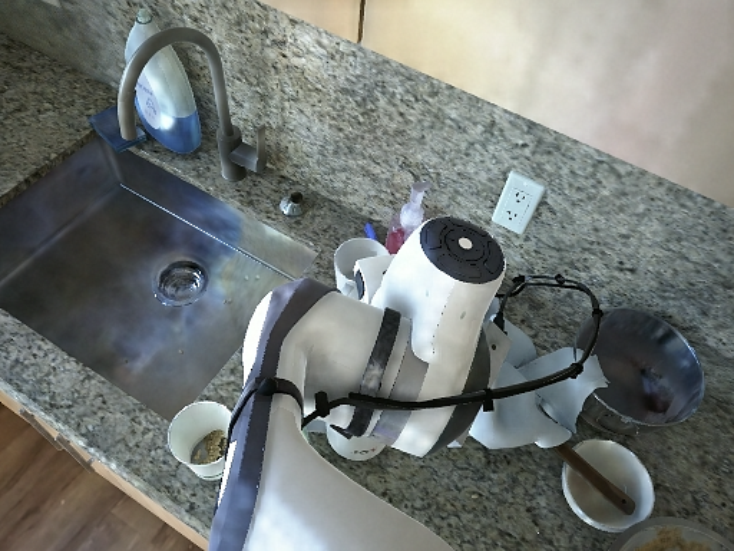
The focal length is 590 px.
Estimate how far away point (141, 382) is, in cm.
109.2
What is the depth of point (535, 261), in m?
0.983
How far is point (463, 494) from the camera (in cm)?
85.8
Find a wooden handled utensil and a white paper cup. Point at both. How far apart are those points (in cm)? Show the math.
Wooden handled utensil: at (614, 498), depth ≈ 81.5 cm
White paper cup: at (191, 441), depth ≈ 84.0 cm
Difference across the image ≈ 59.7 cm
Depth difference = 84.0 - 81.5 = 2.5 cm
Straight-line distance = √(difference across the image² + depth difference²) = √(59.7² + 2.5²) = 59.8 cm
